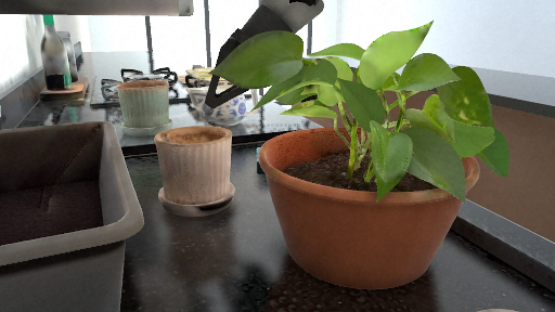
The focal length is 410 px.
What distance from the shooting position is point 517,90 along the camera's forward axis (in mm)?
1449

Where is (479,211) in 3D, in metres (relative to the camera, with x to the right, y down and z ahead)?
(0.243, 0.067, 0.488)

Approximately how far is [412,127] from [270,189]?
0.145 metres

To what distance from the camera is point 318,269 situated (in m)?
0.384

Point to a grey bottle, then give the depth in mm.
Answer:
(51, 62), 1149 mm

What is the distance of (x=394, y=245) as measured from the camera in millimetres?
343

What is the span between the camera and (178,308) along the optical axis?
35.2 cm

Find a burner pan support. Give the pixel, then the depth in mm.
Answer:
(165, 73), 1355 mm

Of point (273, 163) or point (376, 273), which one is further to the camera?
point (273, 163)

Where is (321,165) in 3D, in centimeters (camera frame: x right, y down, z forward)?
(5.1, 1.1, 47.1)

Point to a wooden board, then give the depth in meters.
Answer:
[84,81], 1.351 meters

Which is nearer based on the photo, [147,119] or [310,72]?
[310,72]

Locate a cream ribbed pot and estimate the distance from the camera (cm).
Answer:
(205,157), 49.3 cm

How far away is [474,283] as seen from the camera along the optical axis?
387mm

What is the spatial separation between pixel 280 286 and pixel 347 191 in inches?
4.95

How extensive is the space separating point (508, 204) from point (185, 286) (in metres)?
1.323

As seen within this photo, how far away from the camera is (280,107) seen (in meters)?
1.068

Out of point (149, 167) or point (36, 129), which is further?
point (149, 167)

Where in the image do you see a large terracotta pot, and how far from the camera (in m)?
[359,192], 0.316 m

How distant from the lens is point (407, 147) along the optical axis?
320 millimetres

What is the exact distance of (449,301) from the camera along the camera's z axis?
0.362 m

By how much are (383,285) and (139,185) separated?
39.5 cm
